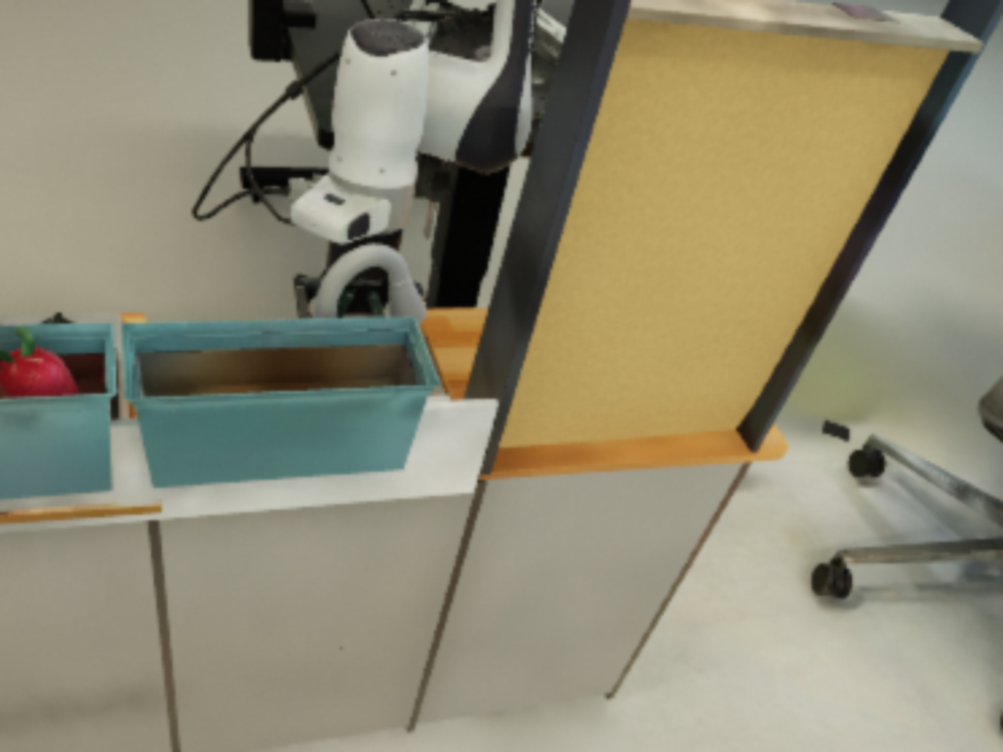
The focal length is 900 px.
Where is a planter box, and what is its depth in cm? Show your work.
Pixel: (343, 400)
Opposite edges: (132, 406), (433, 389)
Size in the image = √((433 - 132)² + (406 - 389)²) = 301 px
Physical size ≈ 24.9 cm
Distance = focal length · physical size / size in the image = 900 · 24.9 / 301 = 74.5 cm
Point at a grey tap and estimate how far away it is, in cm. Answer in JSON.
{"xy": [413, 308], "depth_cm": 89.0}
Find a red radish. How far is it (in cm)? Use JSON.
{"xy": [41, 373], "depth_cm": 71.7}
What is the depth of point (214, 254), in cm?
211.1
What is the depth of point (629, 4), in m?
0.621
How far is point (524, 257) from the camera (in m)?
0.800
